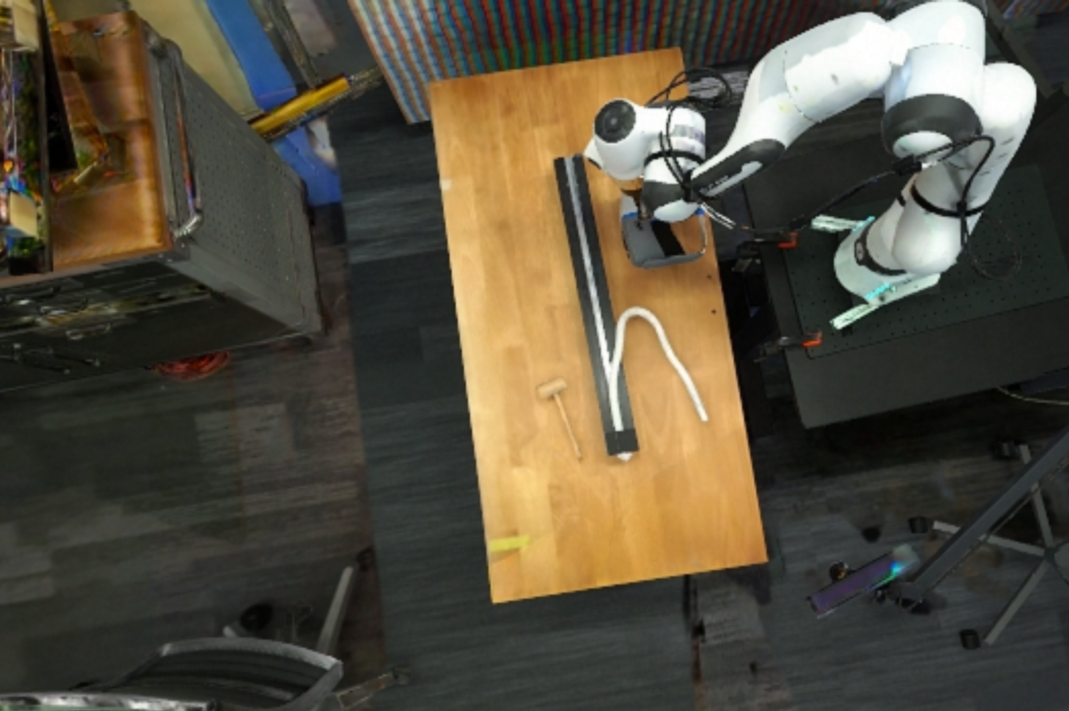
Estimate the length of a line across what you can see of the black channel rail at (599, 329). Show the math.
Physical size: about 68.4 cm
Opposite edges: (566, 157), (624, 459)
Apparent size = sqrt((624 - 566)^2 + (459 - 157)^2) = 308 px
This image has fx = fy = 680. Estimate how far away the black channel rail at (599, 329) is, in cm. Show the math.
Depth = focal length * physical size / apparent size = 680 * 68.4 / 308 = 151.0 cm
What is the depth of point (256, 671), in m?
1.646
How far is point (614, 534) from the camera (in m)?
1.480
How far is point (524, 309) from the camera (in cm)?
153.4
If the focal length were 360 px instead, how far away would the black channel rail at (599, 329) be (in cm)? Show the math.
Depth = focal length * physical size / apparent size = 360 * 68.4 / 308 = 79.9 cm
